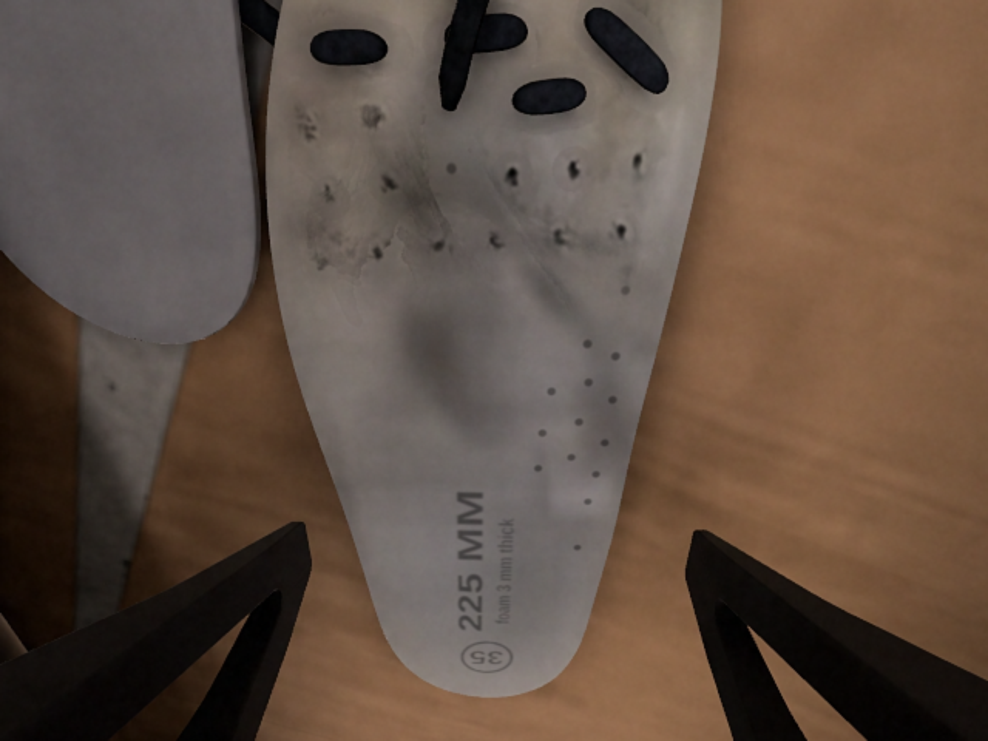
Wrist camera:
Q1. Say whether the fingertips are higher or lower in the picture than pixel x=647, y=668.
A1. higher

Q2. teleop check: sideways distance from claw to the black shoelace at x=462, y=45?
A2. left: 6 mm

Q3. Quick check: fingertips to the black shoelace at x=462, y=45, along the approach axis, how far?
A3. 5 mm

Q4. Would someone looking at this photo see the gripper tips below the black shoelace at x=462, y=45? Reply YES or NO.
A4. YES

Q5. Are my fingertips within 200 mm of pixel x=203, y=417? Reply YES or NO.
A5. YES

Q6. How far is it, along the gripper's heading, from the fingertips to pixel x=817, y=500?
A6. 20 mm

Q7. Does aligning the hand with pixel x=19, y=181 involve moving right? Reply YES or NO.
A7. NO

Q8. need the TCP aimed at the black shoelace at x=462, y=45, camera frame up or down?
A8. up

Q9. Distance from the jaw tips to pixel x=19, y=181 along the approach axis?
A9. 12 mm

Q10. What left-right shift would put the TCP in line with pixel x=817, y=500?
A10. right: 87 mm

